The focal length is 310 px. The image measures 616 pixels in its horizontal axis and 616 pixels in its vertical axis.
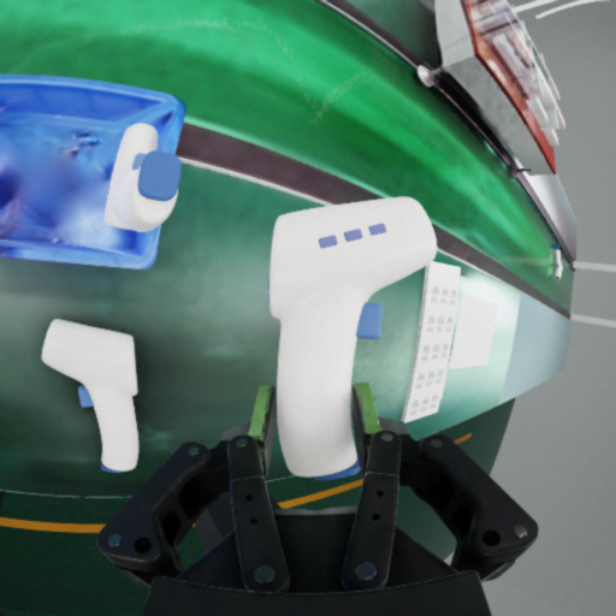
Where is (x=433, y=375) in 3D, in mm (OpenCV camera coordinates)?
(225, 122, 518)

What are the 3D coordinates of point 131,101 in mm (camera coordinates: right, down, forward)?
(-137, -160, 177)

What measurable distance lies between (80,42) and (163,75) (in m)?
0.115

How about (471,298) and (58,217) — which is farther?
(471,298)

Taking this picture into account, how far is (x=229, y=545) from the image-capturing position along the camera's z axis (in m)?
0.071

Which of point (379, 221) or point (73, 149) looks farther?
point (73, 149)

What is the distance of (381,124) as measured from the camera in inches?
16.89

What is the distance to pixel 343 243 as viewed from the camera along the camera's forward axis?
0.143 meters

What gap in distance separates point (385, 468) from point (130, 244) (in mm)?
257

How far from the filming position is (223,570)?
6.2 cm

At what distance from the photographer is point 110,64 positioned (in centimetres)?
21.1

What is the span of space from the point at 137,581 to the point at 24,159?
12.09 inches

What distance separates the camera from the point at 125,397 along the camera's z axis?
23.0 cm

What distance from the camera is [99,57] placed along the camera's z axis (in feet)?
0.660

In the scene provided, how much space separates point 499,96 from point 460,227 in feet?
1.000

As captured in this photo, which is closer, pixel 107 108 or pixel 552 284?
pixel 107 108

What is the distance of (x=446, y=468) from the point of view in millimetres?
92

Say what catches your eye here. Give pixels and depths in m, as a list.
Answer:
- white paper sheet (465, 343): 0.585 m
- thermometer (330, 298): 0.145 m
